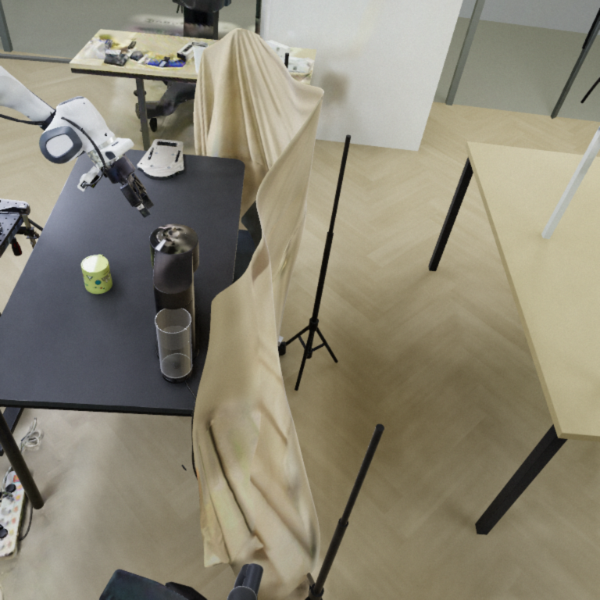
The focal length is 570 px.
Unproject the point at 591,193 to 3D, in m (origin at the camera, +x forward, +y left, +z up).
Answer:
(2.532, -1.291, 0.473)

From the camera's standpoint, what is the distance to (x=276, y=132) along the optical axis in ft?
7.556

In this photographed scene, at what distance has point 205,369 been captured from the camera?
1183 millimetres

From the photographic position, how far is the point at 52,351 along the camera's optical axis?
1.684m

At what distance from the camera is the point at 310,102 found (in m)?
1.880

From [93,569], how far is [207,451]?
89.4cm

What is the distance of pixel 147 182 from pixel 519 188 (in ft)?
5.220

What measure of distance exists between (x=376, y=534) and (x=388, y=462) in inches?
12.28

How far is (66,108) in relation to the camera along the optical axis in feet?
4.715

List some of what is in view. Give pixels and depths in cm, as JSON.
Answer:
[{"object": "clear water tank", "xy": [176, 350], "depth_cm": 154.1}, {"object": "black coffee machine", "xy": [169, 279], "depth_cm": 153.0}, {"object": "yellow green mug", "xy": [95, 267], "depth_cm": 181.1}, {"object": "silver metal plate", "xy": [162, 161], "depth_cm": 239.9}]

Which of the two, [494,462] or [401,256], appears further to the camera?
[401,256]

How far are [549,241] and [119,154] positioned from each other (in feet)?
5.419

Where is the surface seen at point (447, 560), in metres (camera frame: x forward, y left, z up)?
(2.115, -0.546, -0.965)

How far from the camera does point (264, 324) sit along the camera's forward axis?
1.422 metres

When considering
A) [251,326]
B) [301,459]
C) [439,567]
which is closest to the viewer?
[251,326]

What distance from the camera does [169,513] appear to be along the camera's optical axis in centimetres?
212.5

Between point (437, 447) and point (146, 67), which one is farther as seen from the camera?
point (146, 67)

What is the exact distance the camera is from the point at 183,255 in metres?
1.603
